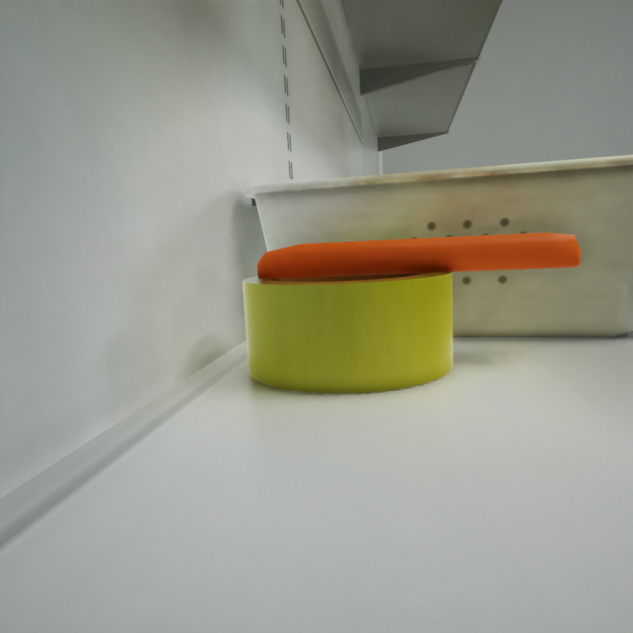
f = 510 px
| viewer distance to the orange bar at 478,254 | 9.0 inches |
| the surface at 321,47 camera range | 26.6 inches |
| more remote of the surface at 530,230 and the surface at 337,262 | The surface at 530,230 |
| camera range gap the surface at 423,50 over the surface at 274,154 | 30.1 inches |
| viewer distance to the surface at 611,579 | 3.6 inches |
